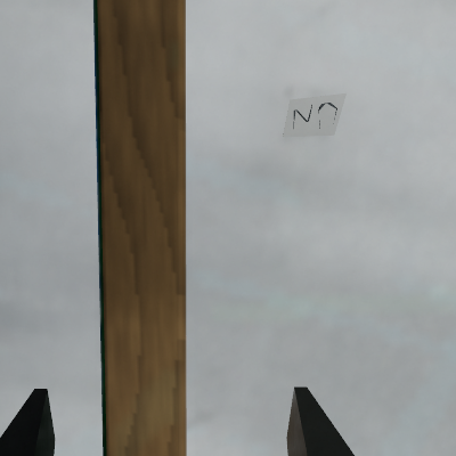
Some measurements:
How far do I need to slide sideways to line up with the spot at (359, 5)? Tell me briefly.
Maybe 6.2 cm to the right.

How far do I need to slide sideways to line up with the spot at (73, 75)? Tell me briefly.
Maybe 3.1 cm to the left.

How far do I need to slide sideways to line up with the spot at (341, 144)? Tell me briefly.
Maybe 5.7 cm to the right.

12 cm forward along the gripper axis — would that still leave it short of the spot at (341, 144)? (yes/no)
Yes

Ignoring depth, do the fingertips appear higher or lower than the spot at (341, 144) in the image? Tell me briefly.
In the image, the fingertips appear lower than the spot at (341, 144).

